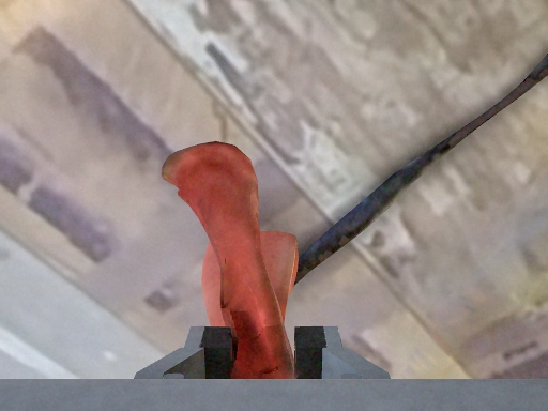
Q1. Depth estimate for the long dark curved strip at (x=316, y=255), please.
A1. 0.386 metres

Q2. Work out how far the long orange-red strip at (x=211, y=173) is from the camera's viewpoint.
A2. 0.210 metres

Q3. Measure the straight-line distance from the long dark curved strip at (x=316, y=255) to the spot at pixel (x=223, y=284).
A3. 0.186 metres

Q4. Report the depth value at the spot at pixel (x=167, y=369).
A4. 0.167 metres

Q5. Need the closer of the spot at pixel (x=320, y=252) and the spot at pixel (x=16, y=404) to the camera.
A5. the spot at pixel (x=16, y=404)

